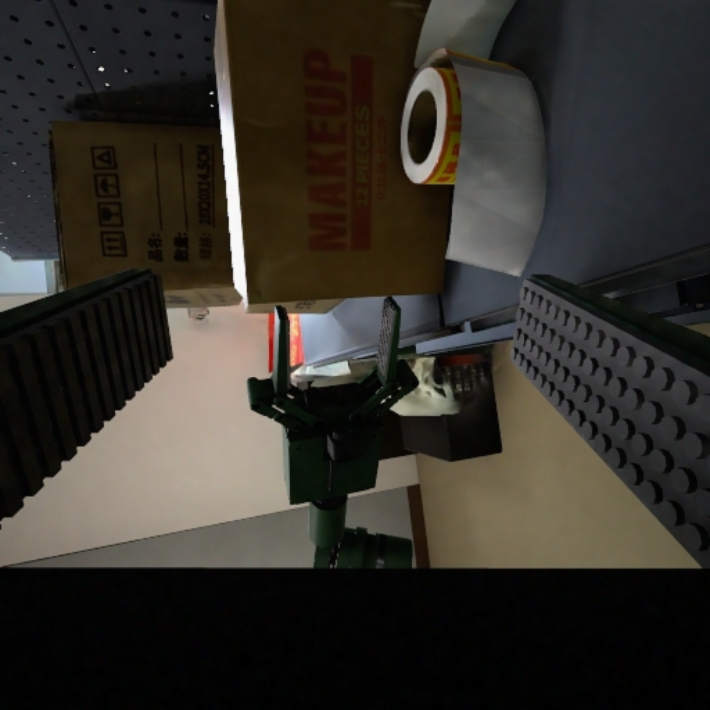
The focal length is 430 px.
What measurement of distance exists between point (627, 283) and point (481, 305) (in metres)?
0.10

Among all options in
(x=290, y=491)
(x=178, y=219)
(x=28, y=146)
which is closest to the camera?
(x=290, y=491)

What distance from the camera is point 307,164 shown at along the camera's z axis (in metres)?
0.31

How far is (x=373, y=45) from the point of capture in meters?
0.30

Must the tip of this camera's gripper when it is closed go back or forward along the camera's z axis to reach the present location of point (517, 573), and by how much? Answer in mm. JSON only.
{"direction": "back", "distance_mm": 98}

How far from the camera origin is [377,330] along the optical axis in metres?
0.54

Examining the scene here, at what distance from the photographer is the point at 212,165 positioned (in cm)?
49.4

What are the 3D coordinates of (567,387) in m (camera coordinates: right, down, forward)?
(0.040, 0.006, 0.082)

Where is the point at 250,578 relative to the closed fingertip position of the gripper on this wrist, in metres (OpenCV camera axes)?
(-0.002, 0.026, -0.099)

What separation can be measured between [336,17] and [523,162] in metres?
0.16

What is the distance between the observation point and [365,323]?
0.59 metres

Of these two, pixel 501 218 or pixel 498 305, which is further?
pixel 498 305

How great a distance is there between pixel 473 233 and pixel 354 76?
0.471 feet

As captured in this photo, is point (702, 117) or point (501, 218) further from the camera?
point (501, 218)

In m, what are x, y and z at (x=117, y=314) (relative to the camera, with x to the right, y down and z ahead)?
(-0.046, -0.008, 0.083)

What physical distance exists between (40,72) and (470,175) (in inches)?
17.11

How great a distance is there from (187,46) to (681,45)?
400 mm

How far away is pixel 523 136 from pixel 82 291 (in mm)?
249

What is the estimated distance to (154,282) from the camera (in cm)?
10.1

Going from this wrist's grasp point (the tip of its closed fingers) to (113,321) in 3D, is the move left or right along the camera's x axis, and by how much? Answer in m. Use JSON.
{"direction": "left", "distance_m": 0.043}

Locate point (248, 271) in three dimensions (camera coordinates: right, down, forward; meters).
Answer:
(-0.077, -0.061, 0.312)

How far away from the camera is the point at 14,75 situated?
0.41m

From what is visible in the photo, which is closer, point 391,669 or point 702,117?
point 391,669

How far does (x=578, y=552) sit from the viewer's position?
1.67 metres

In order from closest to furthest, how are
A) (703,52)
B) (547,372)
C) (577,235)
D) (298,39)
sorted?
(547,372)
(703,52)
(577,235)
(298,39)

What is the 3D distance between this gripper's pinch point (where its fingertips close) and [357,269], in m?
0.23

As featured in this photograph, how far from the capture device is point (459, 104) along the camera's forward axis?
0.25m
